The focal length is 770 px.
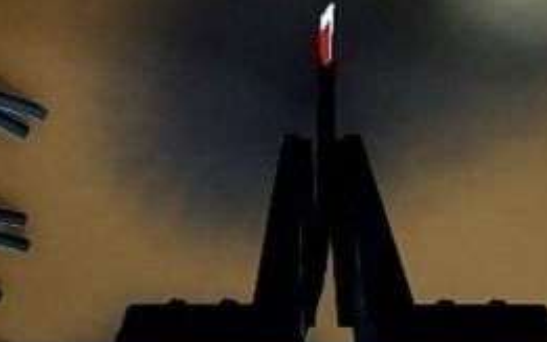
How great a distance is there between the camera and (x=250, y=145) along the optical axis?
225mm

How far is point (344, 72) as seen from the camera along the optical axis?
0.694 ft

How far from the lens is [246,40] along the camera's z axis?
8.19 inches

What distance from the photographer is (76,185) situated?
9.26 inches

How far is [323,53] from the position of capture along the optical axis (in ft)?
0.504

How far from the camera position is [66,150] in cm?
22.9

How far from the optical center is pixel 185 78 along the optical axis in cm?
21.5

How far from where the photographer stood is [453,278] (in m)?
0.246

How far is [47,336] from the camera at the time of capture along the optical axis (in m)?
0.268

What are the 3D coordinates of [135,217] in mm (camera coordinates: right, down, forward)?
(-42, 14, 240)

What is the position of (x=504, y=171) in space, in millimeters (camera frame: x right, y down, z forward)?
(67, 0, 225)

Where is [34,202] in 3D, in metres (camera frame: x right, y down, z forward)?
(-0.073, 0.009, 0.239)

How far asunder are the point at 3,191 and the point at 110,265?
0.132ft
